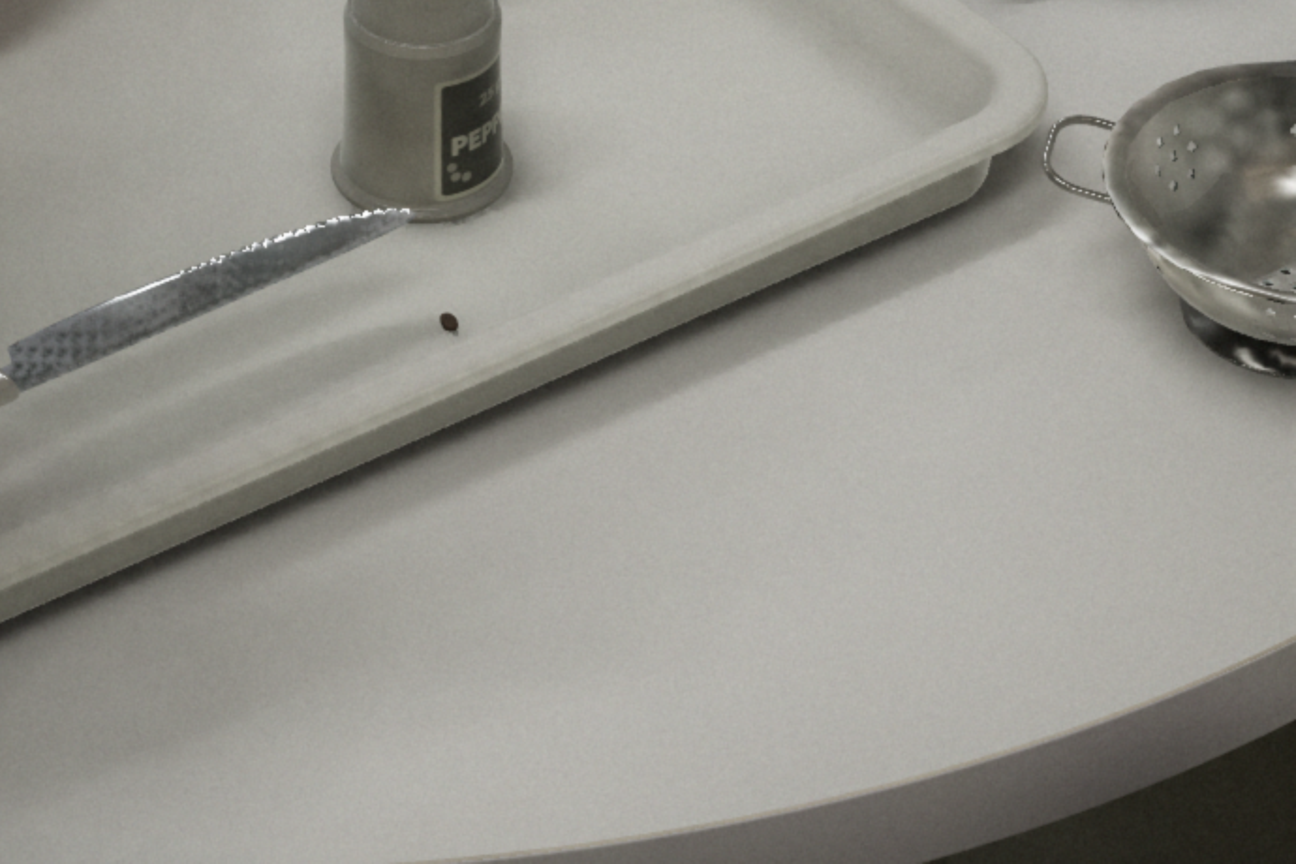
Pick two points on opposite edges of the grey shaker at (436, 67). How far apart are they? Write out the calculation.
Physical span ≈ 3.9 cm
Edges: (344, 67), (501, 67)
Span in pixels = 501 - 344 = 157 px
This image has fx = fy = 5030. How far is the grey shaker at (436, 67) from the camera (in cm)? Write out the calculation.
Depth = focal length × physical span / span in pixels = 5030 × 3.9 / 157 = 124.9 cm
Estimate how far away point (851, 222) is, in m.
1.248
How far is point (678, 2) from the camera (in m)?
1.340
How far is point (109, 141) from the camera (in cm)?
128.3
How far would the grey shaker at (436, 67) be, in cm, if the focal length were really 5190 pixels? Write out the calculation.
Depth = focal length × physical span / span in pixels = 5190 × 3.9 / 157 = 128.9 cm
